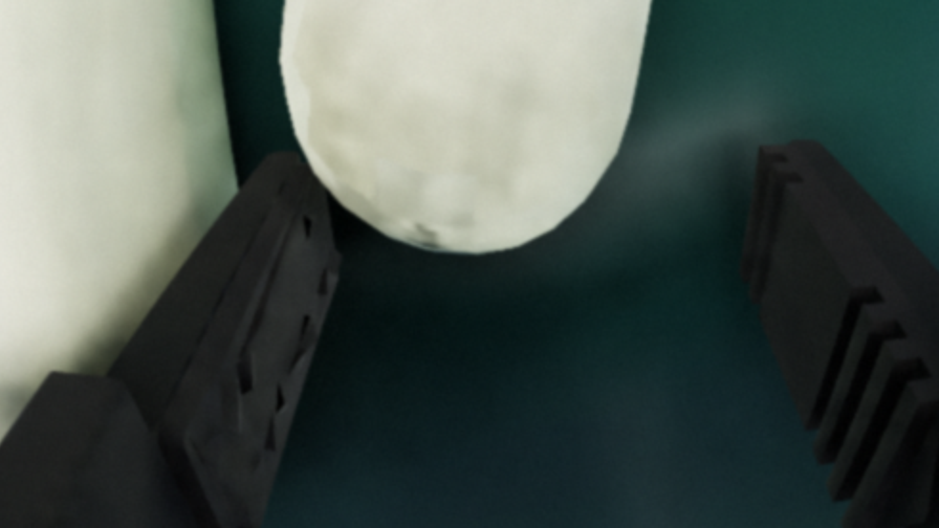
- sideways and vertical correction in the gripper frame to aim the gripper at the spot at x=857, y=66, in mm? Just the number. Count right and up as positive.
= (42, 11)
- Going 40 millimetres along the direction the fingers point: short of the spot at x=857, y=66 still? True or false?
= False.
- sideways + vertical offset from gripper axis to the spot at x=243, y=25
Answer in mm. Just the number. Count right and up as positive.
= (-39, 15)
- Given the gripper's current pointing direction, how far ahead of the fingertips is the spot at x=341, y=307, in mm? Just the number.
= 6
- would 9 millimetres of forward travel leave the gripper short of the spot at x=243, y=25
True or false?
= True.
